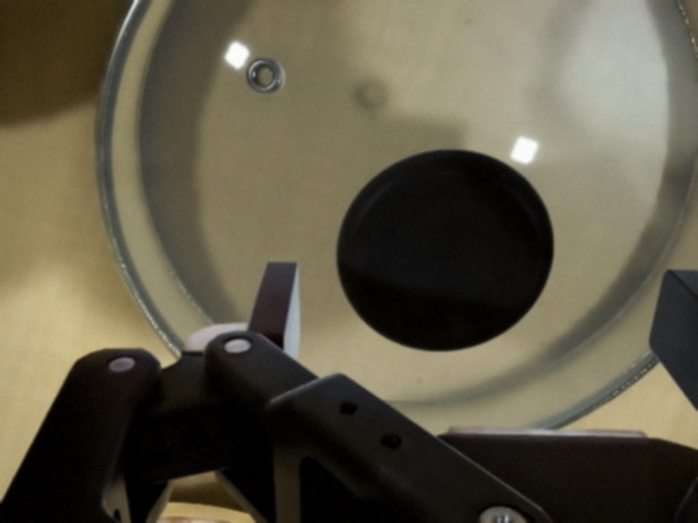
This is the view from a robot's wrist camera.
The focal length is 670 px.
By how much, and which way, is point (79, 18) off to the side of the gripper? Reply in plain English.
Probably 0.120 m left.

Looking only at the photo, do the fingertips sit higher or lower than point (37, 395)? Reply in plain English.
The fingertips are higher in the photo.

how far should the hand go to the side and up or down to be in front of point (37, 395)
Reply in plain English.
It needs 0.161 m left and 0.089 m down.

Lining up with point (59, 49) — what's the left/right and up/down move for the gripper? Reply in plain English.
Adjust 0.128 m left and 0.048 m up.

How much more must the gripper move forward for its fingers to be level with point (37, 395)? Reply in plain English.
Still 0.073 m.

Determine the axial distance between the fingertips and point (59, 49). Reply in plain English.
Roughly 0.074 m ahead of the tips.

